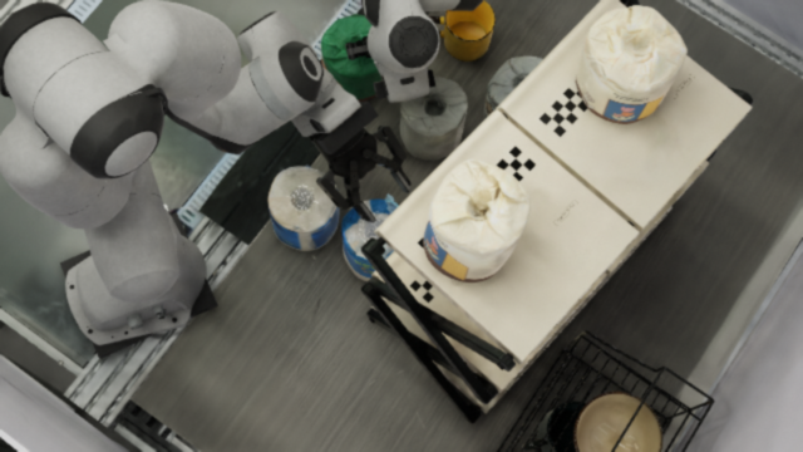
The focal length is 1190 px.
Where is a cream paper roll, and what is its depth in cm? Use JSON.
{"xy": [632, 55], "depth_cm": 146.5}
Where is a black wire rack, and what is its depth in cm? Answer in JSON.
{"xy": [709, 402], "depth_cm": 167.1}
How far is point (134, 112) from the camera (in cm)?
125.2
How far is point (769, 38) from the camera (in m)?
2.128
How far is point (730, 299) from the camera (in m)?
1.947
